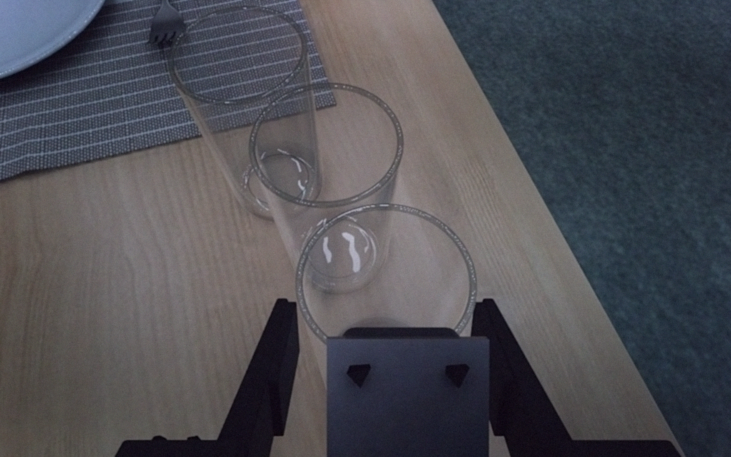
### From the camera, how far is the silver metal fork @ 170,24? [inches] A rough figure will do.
15

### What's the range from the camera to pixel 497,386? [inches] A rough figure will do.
6

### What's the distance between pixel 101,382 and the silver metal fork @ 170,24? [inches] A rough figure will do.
11

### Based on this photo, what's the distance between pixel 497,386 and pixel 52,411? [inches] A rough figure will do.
9

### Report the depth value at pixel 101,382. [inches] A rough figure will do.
10

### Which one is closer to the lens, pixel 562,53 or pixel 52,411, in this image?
pixel 52,411

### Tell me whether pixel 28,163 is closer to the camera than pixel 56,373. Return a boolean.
False

